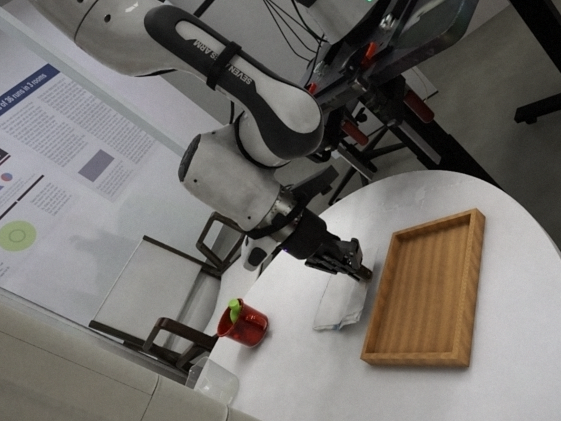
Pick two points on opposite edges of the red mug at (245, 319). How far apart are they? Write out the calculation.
Physical span ≈ 7.9 cm
Edge pixels: (233, 340), (253, 308)
Span in the image = √((253 − 233)² + (340 − 308)²) = 38 px
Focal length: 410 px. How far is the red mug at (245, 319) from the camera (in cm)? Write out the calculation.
Depth = focal length × physical span / span in the image = 410 × 7.9 / 38 = 85.2 cm
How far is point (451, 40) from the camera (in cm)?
60.1
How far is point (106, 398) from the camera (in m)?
0.279
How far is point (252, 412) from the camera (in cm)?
78.2
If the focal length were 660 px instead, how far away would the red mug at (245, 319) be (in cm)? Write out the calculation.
Depth = focal length × physical span / span in the image = 660 × 7.9 / 38 = 137.2 cm
